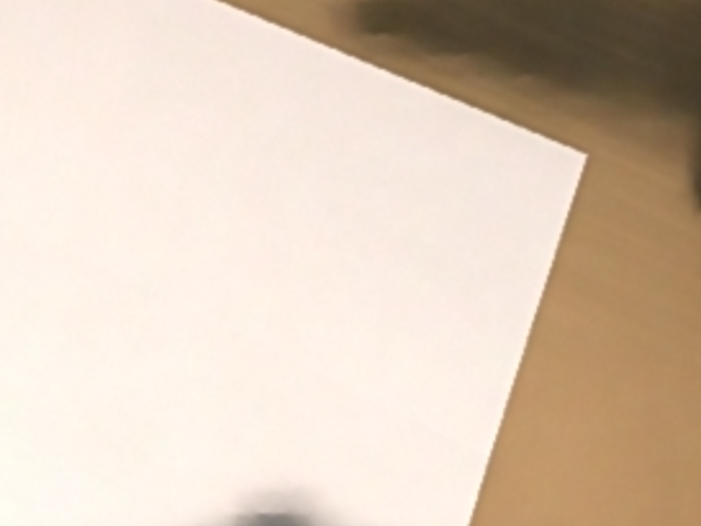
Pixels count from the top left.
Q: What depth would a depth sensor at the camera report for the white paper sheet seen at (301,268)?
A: Around 6.5 in
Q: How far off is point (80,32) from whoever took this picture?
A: Around 7.3 in
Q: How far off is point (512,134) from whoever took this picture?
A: Around 7.9 in
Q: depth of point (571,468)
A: Around 6.1 in
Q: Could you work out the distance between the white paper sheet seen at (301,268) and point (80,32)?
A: Around 4.5 in
